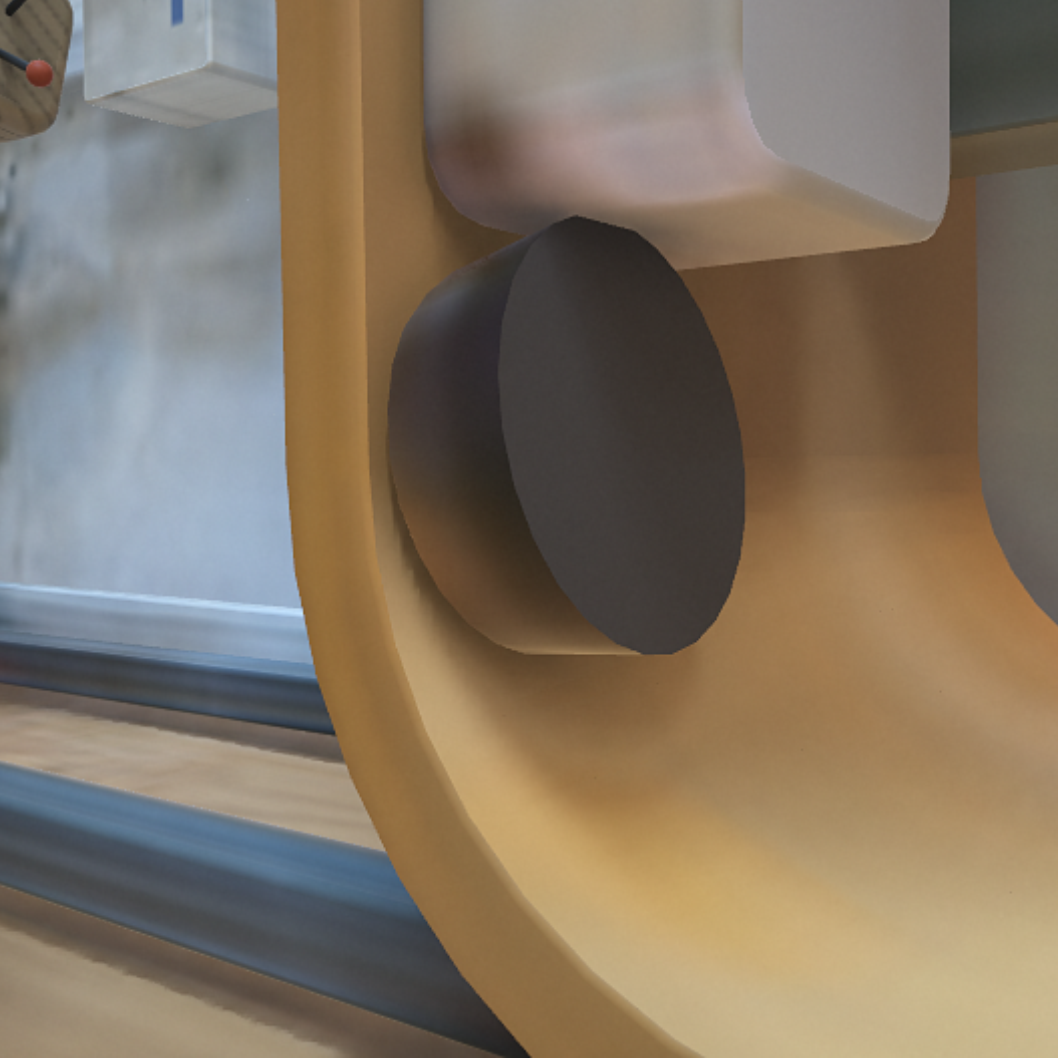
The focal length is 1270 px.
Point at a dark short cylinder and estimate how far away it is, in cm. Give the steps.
Position in the image: (557, 384)
Opposite edges: (566, 218), (566, 654)
Size in the image = 654 − 218 = 436 px
Actual size ≈ 5.6 cm
Distance = focal length × actual size ÷ size in the image = 1270 × 5.6 ÷ 436 = 16.3 cm
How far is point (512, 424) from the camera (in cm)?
14.9
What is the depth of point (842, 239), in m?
0.19
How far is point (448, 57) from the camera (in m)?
0.16
